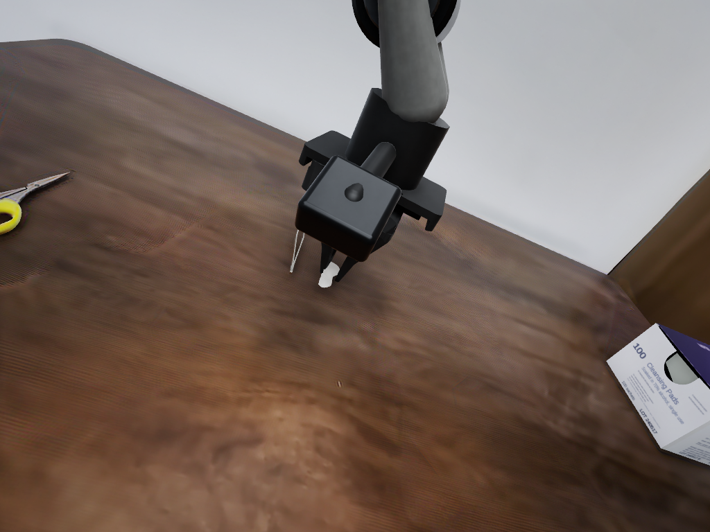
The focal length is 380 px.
[INFO] nearer item, the surface at column 352, row 236 vs the surface at column 51, row 278: The surface at column 352, row 236
[INFO] the yellow handled scissors located at column 8, row 208 distance from viewpoint: 254 millimeters
[INFO] distance the yellow handled scissors located at column 8, row 208 to the surface at column 51, row 278: 68 millimeters
[INFO] range the surface at column 32, row 475 to the surface at column 251, row 215: 256 millimeters
[INFO] deeper object, the surface at column 32, row 475 vs the surface at column 194, row 181: The surface at column 194, row 181
[INFO] est. distance the surface at column 541, row 409 to the surface at column 352, row 236: 247 millimeters
[INFO] the surface at column 251, row 215 vs the surface at column 423, row 511 nearer camera: The surface at column 423, row 511
